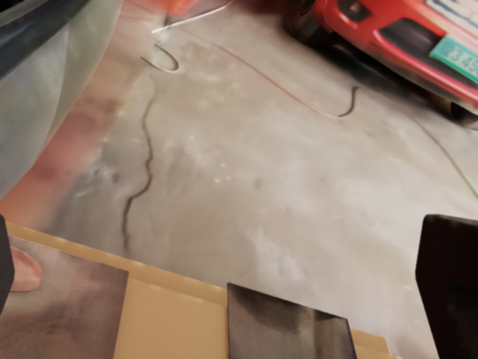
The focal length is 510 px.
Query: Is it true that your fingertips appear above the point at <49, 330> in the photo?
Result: yes
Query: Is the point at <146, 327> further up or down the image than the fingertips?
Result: down
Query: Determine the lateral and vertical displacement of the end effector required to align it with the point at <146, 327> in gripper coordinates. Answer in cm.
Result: left: 4.3 / down: 12.0
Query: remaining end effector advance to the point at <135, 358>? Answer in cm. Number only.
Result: 10.6
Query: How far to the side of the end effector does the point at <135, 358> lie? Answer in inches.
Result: left: 1.8
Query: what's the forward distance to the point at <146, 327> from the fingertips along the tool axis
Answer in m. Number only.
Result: 0.125
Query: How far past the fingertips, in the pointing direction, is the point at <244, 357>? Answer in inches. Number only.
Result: 5.1
